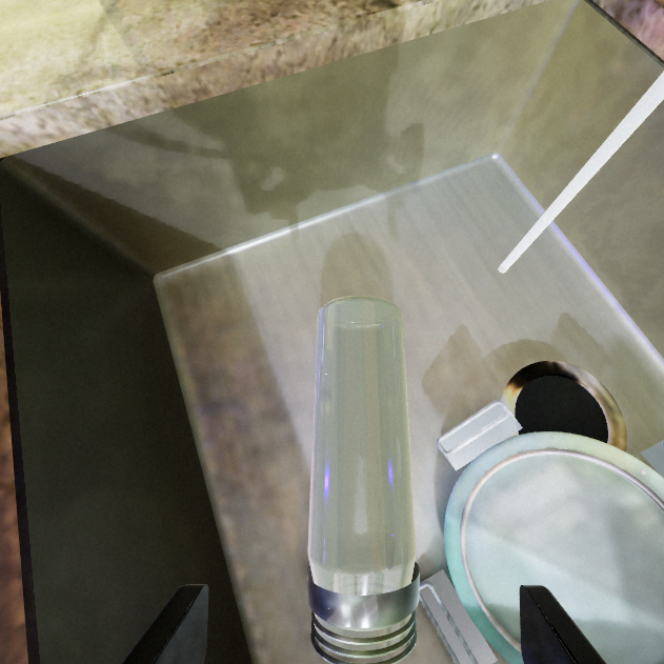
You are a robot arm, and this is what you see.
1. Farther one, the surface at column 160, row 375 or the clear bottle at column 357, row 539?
The surface at column 160, row 375 sits farther back.
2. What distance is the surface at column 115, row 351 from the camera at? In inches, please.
Maybe 8.1 in.
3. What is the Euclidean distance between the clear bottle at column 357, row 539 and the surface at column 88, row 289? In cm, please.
approx 22.3 cm
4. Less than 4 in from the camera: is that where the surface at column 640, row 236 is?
nope
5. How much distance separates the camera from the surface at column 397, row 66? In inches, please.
Roughly 8.0 in.
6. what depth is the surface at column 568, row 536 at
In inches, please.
6.9 in or so.
